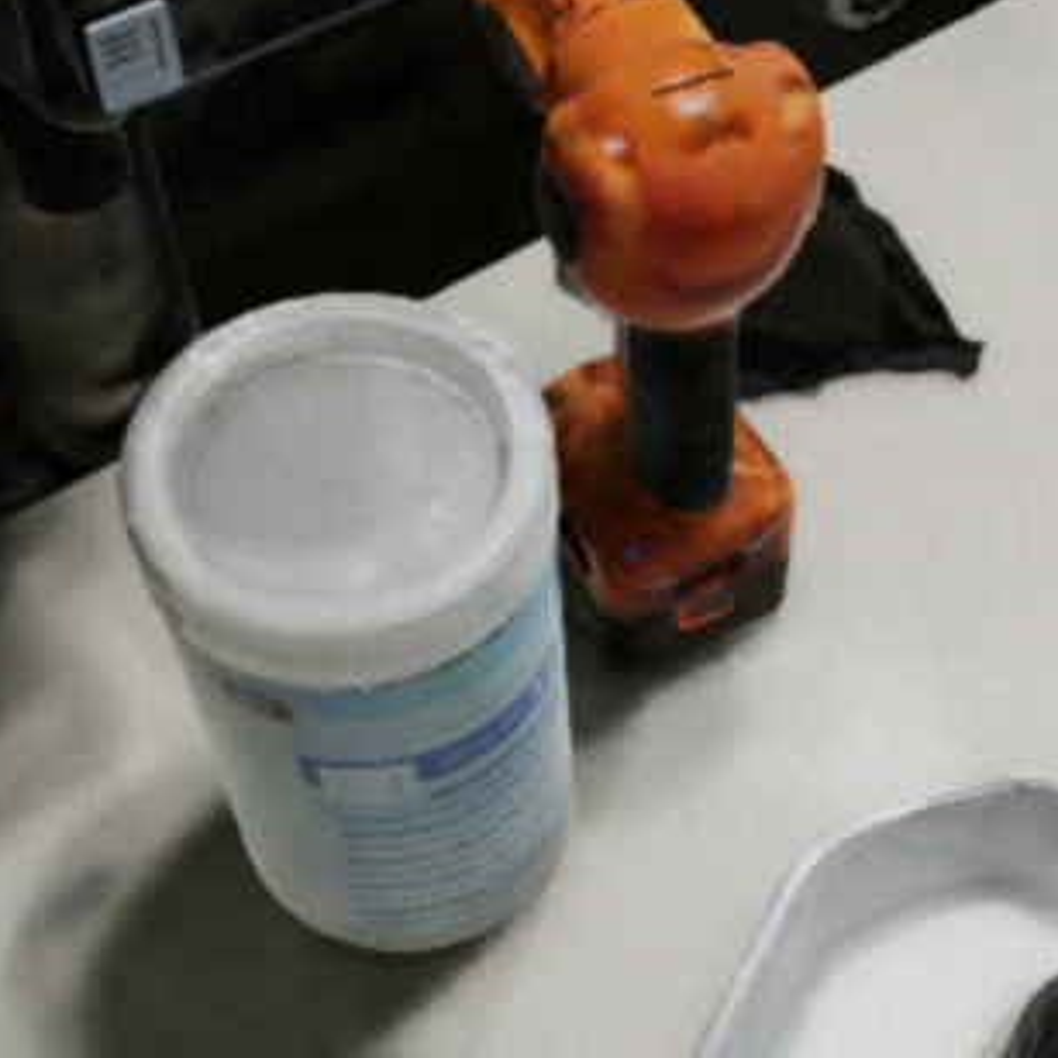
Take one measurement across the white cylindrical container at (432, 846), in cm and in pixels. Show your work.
Physical span ~ 10.1 cm
Edges: (231, 802), (568, 730)
Apparent span = sqrt((568 - 231)**2 + (802 - 730)**2) = 345 px
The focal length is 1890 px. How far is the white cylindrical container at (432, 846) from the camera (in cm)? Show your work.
Depth = focal length * physical span / apparent span = 1890 * 10.1 / 345 = 55.3 cm
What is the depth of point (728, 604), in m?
0.667
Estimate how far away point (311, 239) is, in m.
1.562
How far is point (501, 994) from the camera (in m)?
0.605
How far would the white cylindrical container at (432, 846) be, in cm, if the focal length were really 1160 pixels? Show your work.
Depth = focal length * physical span / apparent span = 1160 * 10.1 / 345 = 34.0 cm
